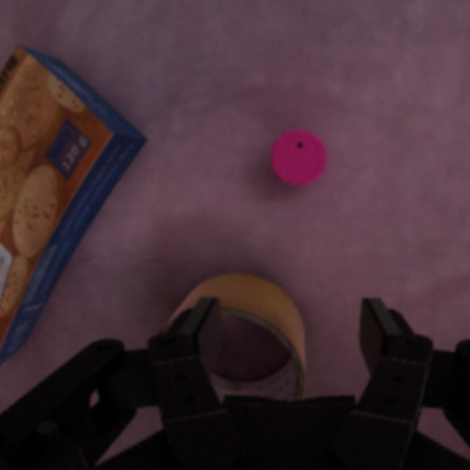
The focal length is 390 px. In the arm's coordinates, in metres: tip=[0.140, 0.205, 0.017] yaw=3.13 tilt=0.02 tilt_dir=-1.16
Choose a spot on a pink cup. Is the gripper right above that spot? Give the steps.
Pink cup: at (293, 150)
Spot straight below the gripper: (292, 264)
Error right in the picture ≈ 0.000 m
Error up in the picture ≈ 0.069 m
Picture right, in the arm's axes = (cos(yaw), sin(yaw)) = (cos(3.13), sin(3.13)) = (-1.000, 0.012)
Picture up, in the arm's axes = (-sin(yaw), cos(yaw)) = (-0.012, -1.000)
Move = error right × picture right + error up × picture up = 0.000 × (-1.000, 0.012) + 0.069 × (-0.012, -1.000) = (-0.001, -0.069) m
Target = tip + move = (0.140, 0.205) + (-0.001, -0.069) = (0.139, 0.136) m
Length of the move = √((-0.001)² + (-0.069)²) = 0.069 m
Lined up (within 0.02 m)? 0.069 ≥ 0.02, so no
